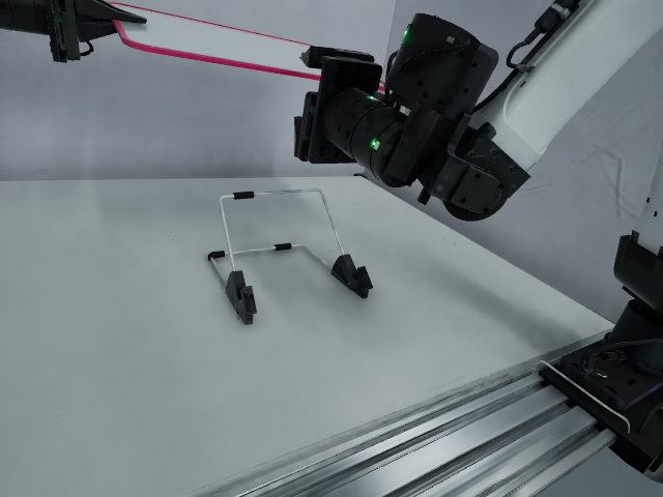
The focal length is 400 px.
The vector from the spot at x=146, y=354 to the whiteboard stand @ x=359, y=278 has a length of 27.5cm.
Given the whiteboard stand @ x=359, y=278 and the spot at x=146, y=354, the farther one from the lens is the whiteboard stand @ x=359, y=278.
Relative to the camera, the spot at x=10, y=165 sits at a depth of 74.4cm.
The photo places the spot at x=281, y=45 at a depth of 66.6cm.
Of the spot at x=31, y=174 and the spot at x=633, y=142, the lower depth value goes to the spot at x=633, y=142.
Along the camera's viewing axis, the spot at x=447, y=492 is 30.4cm out.
